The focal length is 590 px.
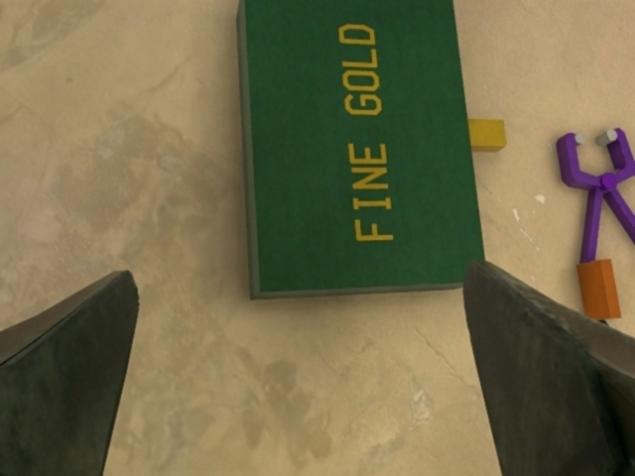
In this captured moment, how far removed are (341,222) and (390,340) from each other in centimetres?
8.3

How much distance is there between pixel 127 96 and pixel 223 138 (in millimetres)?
59

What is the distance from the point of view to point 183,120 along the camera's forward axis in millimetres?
343

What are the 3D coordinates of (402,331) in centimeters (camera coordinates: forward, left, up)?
(34.8, -5.0, -5.5)

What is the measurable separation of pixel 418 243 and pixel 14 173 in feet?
0.717

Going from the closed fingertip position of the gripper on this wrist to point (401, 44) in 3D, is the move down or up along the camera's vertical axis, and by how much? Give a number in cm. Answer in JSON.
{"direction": "up", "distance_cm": 11.5}

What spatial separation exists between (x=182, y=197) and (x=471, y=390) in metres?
0.203

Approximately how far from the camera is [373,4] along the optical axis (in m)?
0.338

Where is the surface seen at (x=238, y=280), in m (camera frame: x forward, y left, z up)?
(0.332, 0.044, -0.024)

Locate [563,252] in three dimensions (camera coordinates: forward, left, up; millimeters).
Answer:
(384, -159, -9)

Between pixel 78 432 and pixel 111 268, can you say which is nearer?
pixel 78 432

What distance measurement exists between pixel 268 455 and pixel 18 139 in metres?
0.217

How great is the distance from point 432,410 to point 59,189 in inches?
9.54

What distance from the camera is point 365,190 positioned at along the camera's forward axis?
12.38 inches

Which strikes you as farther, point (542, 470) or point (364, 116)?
point (364, 116)

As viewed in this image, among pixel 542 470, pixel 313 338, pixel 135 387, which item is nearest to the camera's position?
pixel 542 470

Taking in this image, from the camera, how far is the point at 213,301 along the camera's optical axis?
0.327 metres

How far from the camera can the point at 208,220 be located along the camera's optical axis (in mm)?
335

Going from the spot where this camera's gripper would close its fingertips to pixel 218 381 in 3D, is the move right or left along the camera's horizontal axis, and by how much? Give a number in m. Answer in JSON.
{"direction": "left", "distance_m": 0.048}

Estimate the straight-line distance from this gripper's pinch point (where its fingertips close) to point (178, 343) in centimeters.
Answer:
19.5

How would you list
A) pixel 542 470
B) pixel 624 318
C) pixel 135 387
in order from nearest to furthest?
pixel 542 470, pixel 135 387, pixel 624 318

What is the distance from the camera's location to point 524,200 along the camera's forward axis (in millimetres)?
385

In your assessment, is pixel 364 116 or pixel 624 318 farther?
pixel 624 318

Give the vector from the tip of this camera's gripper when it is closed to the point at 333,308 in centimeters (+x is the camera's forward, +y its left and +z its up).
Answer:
(19.8, -1.5, -3.6)

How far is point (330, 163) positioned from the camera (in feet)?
1.027

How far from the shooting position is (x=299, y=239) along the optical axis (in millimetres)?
301

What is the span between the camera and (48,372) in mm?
103
